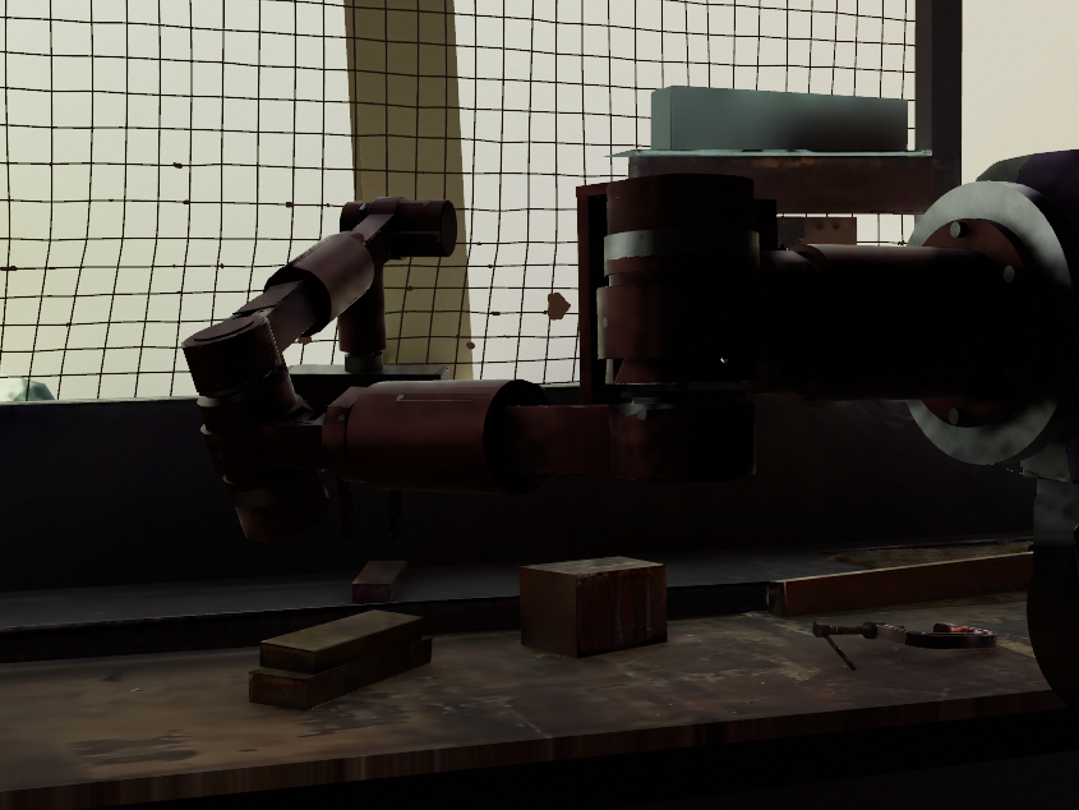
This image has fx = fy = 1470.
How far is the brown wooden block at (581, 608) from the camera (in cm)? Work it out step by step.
Physical span ≈ 13.2 cm
Endpoints: (519, 611), (666, 604)
Apparent span = √((666 − 519)² + (611 − 604)²) = 147 px
Distance = focal length × physical span ÷ apparent span = 1470 × 13.2 ÷ 147 = 132.0 cm
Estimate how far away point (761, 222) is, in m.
0.85
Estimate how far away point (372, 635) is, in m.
1.16
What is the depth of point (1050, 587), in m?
0.98
